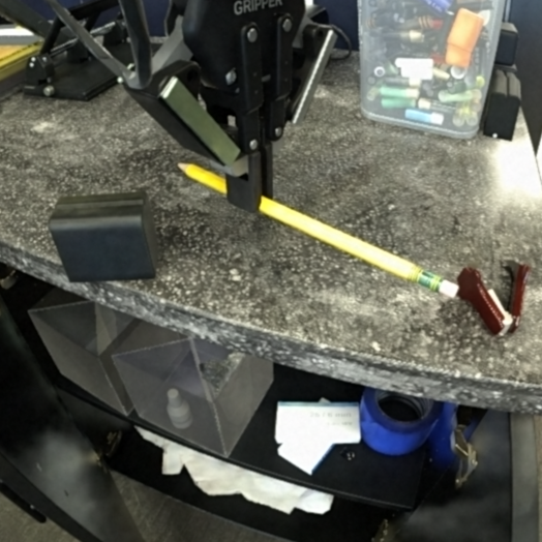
distance from camera to point x=149, y=519: 97.3 cm
depth of the yellow pencil at x=368, y=253: 22.5 cm
lens-to-point x=340, y=185 distance: 43.4 cm
point x=410, y=485 depth estimate: 58.3 cm
depth of point x=477, y=245: 36.4 cm
